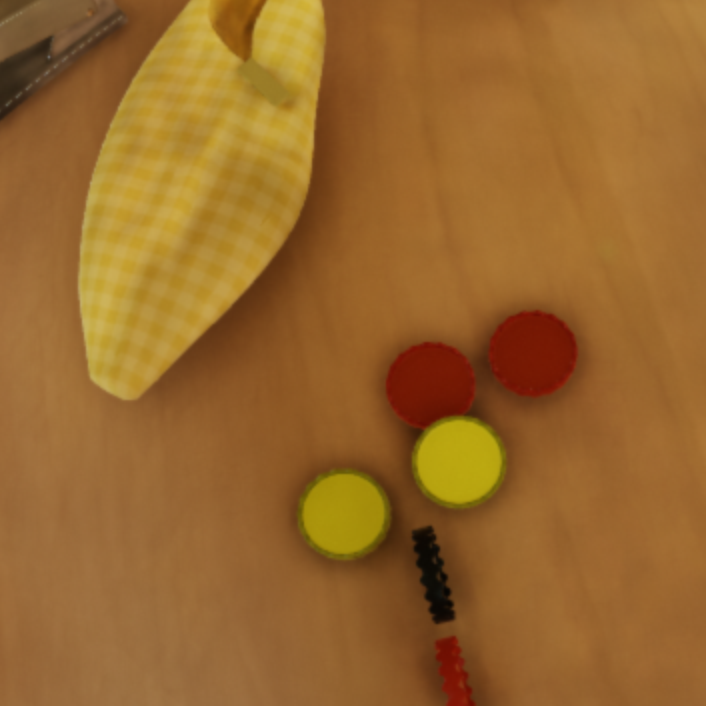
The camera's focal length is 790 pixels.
The surface at x=33, y=507 has a depth from the camera of 29.2 cm.
Looking through the camera, the red disc at pixel x=545, y=343 is about 27.4 cm away.
From where the picture was taken, the yellow disc at pixel x=445, y=461 is about 26.2 cm away.
Straight-line distance, the yellow disc at pixel x=445, y=461 to the gray stapler at pixel x=7, y=25: 29.2 cm.
The distance from the camera to the gray stapler at pixel x=7, y=25 comes out to 34.1 cm.
Comparing the surface at x=449, y=233 with the surface at x=651, y=643, the object at greater depth is the surface at x=449, y=233.
The surface at x=223, y=1 and the red disc at pixel x=545, y=343 sit about 19.7 cm from each other.
